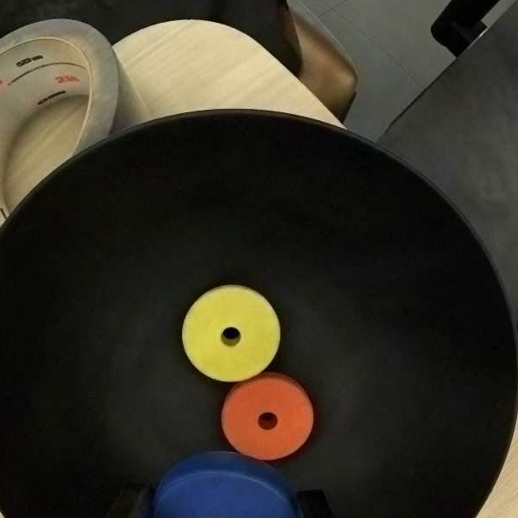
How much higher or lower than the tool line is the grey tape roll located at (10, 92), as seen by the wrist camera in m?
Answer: 0.146m up
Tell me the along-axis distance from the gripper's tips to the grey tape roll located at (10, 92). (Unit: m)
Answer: around 0.037m
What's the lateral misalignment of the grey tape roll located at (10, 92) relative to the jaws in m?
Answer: 0.101m left
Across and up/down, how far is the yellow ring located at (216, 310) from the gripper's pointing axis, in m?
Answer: 0.005m left, 0.051m up
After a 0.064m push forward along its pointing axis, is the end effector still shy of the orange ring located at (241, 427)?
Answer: no
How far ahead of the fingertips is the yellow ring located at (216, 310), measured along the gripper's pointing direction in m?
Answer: around 0.049m
